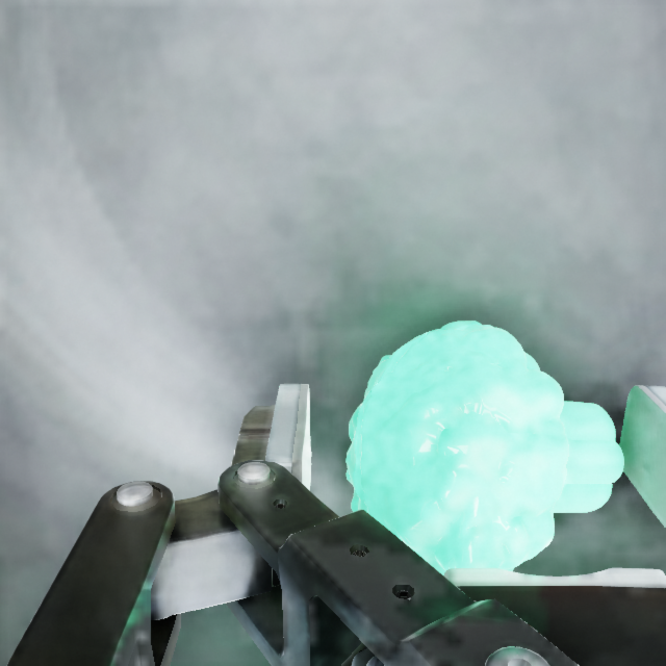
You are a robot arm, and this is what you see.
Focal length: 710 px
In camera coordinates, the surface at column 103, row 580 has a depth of 9.3 cm.
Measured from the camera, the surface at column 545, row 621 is 8.9 cm away.
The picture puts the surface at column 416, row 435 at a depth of 13.1 cm.
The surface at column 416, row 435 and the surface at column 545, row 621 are 4.7 cm apart.
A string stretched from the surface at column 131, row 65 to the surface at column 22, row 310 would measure 5.6 cm.
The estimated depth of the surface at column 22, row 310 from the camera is 15.0 cm.
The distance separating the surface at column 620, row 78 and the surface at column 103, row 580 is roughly 12.3 cm.
